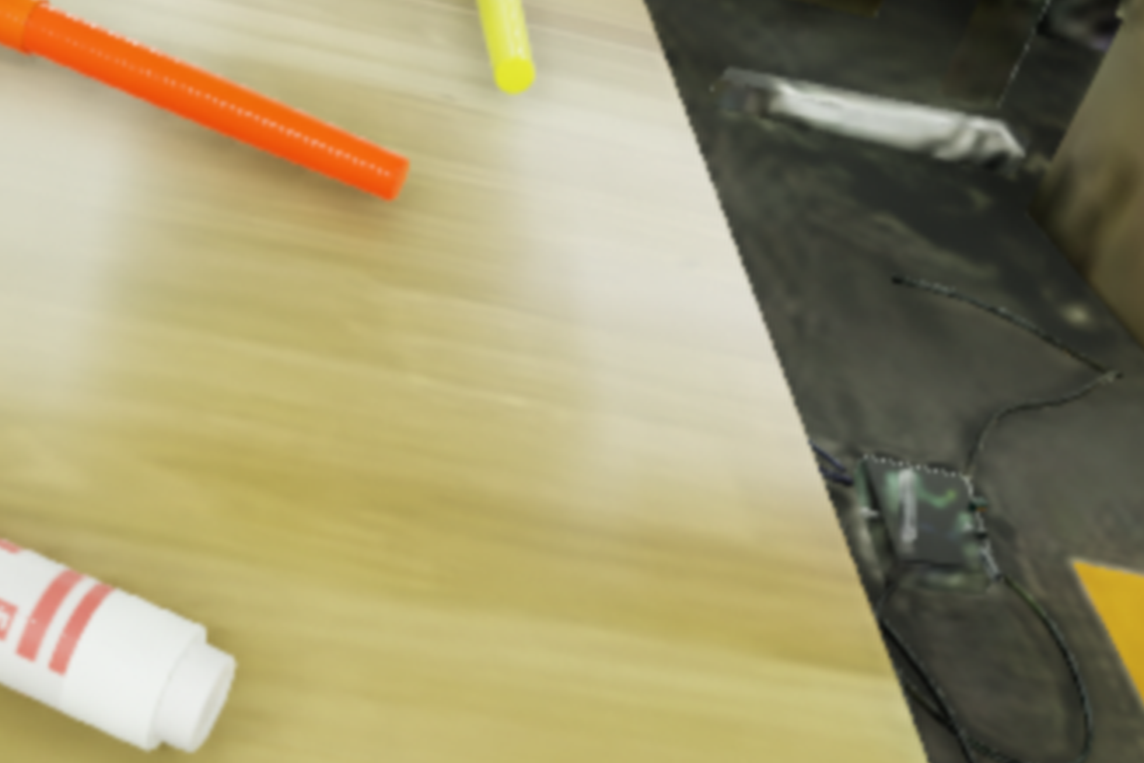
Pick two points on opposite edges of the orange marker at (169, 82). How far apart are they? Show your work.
True size ≈ 7.5 cm
Endpoints: (28, 22), (401, 182)
Apparent size = √((401 - 28)² + (182 - 22)²) = 406 px
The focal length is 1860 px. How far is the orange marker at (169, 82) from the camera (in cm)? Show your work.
Distance from the camera = focal length × true size / apparent size = 1860 × 7.5 / 406 = 34.4 cm
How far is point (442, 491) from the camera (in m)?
0.263
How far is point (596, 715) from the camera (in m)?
0.231
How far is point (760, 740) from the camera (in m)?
0.235
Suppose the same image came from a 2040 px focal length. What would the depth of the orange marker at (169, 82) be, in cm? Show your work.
Distance from the camera = focal length × true size / apparent size = 2040 × 7.5 / 406 = 37.7 cm
